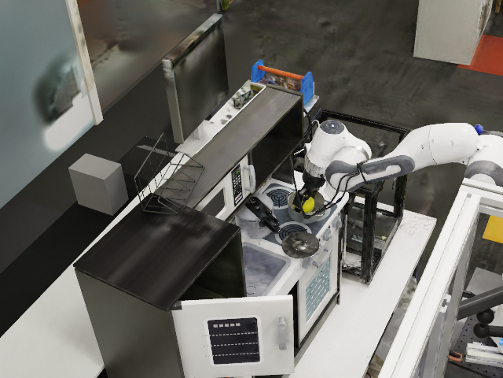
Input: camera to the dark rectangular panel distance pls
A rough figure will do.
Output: From where the picture was taken, the dark rectangular panel is about 2.5 m away.
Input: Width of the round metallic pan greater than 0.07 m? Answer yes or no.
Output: yes
